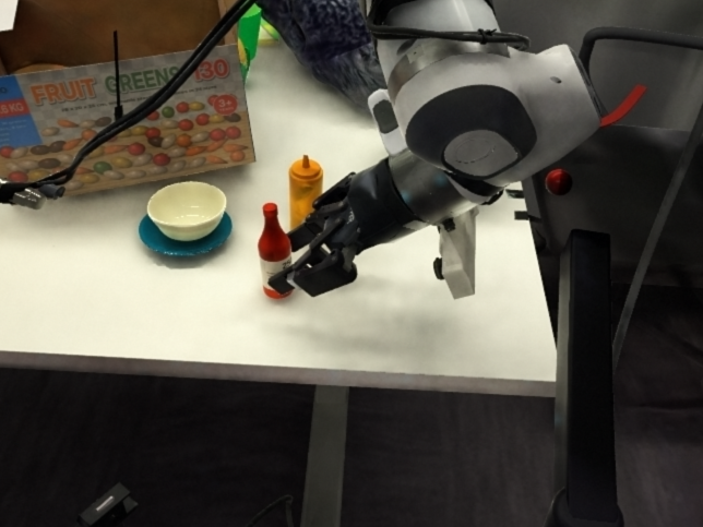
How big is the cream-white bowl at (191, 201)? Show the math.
Real span ≈ 8.0 cm
Edge pixels: (147, 211), (223, 211)
Span in the image = 223 - 147 = 76 px
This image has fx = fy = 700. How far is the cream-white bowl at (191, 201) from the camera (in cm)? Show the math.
Distance from the camera = focal length * real span / span in the image = 700 * 8.0 / 76 = 73.7 cm
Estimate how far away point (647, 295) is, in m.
1.912
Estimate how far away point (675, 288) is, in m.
1.943
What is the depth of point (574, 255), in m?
0.343
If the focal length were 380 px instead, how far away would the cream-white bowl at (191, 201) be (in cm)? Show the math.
Distance from the camera = focal length * real span / span in the image = 380 * 8.0 / 76 = 40.0 cm
